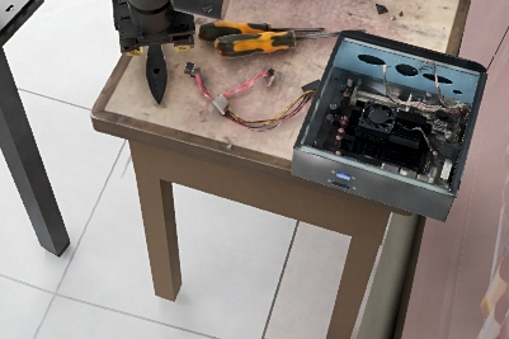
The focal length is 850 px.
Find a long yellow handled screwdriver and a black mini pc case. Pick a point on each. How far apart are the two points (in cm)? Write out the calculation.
Long yellow handled screwdriver: pixel (259, 42), depth ≈ 114.2 cm
Black mini pc case: pixel (383, 114), depth ≈ 104.4 cm
Offset across the image ≈ 17.8 cm
Depth offset = 114.2 - 104.4 = 9.8 cm
Straight-line distance = √(offset across the image² + depth offset²) = √(17.8² + 9.8²) = 20.3 cm
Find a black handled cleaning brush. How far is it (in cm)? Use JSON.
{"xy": [158, 88], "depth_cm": 112.9}
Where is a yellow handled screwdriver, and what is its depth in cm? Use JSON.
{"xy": [215, 29], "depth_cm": 115.8}
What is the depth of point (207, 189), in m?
1.235
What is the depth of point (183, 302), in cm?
164.3
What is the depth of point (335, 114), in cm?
107.6
